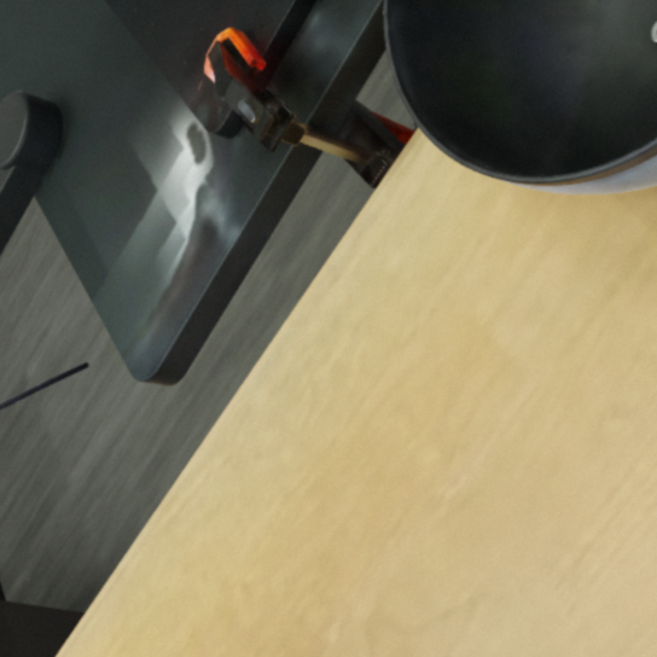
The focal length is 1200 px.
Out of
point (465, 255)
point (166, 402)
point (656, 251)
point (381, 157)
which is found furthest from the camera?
point (166, 402)

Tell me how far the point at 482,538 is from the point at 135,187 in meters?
0.312

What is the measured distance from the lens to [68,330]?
7.323 ft

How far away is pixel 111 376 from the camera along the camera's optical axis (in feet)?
6.881

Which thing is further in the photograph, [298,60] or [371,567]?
[298,60]

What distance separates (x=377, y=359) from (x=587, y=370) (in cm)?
11.9

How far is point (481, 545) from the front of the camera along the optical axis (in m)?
0.528

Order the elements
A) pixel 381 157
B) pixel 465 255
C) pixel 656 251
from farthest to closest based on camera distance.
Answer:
pixel 381 157
pixel 465 255
pixel 656 251

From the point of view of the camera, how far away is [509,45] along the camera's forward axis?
529 mm

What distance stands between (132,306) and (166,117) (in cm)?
11.4

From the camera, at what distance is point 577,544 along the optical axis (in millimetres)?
494

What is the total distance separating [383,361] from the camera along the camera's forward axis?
586mm

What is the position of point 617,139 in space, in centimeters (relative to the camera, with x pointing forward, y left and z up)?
(49.6, -11.8, 7.8)

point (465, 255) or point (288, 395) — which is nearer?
point (465, 255)

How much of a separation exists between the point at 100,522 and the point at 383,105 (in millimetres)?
869

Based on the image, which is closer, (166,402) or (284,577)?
(284,577)

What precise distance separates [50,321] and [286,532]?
1753 mm

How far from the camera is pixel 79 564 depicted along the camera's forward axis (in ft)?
6.796

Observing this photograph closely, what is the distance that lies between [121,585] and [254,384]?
0.514ft

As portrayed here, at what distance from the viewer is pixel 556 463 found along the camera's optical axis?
19.95 inches

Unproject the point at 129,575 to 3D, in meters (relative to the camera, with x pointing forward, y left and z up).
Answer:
(0.706, 0.117, -0.144)

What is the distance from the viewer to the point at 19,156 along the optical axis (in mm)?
778

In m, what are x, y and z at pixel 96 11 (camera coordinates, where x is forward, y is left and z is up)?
(0.787, 0.157, 0.215)
